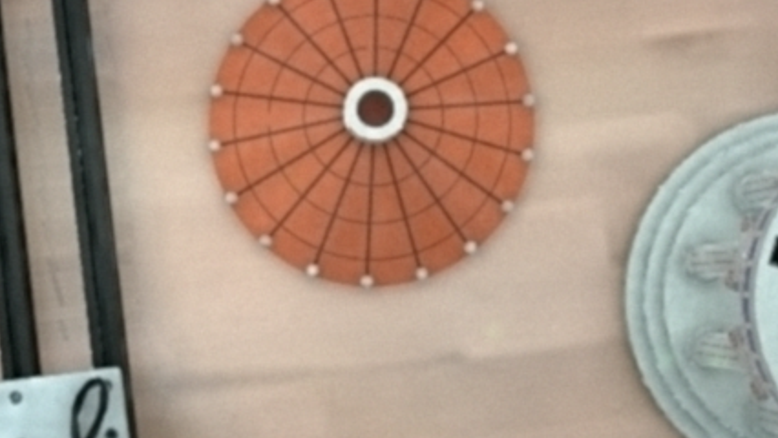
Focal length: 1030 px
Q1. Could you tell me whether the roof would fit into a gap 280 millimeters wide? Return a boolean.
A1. True

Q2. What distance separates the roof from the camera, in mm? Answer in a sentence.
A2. The camera is 623 millimeters from the roof.

